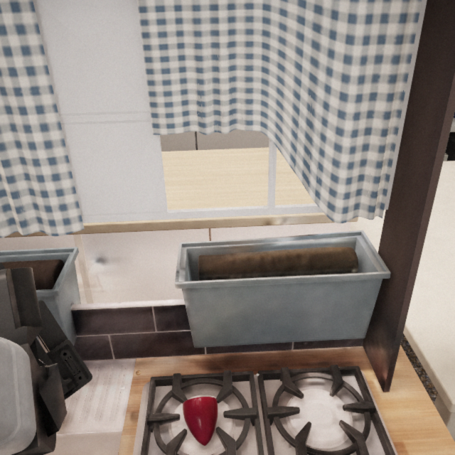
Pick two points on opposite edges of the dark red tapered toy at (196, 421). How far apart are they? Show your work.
Physical size ≈ 3.6 cm
Opposite edges: (184, 421), (216, 421)
Apparent size = 216 − 184 = 32 px
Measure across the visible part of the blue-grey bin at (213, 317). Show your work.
Physical size ≈ 24.1 cm
Opposite edges: (183, 296), (381, 282)
Apparent size = √((381 − 183)² + (296 − 282)²) = 198 px
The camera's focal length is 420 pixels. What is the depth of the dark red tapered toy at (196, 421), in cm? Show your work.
Depth = focal length × physical size / apparent size = 420 × 3.6 / 32 = 47.2 cm
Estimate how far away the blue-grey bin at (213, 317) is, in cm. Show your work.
Depth = focal length × physical size / apparent size = 420 × 24.1 / 198 = 51.1 cm
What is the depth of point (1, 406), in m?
0.193
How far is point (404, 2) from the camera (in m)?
0.381
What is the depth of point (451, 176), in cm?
123.2
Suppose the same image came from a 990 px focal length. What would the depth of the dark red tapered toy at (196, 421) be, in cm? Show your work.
Depth = focal length × physical size / apparent size = 990 × 3.6 / 32 = 111.4 cm
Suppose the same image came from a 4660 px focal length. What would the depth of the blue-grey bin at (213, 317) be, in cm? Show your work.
Depth = focal length × physical size / apparent size = 4660 × 24.1 / 198 = 567.2 cm
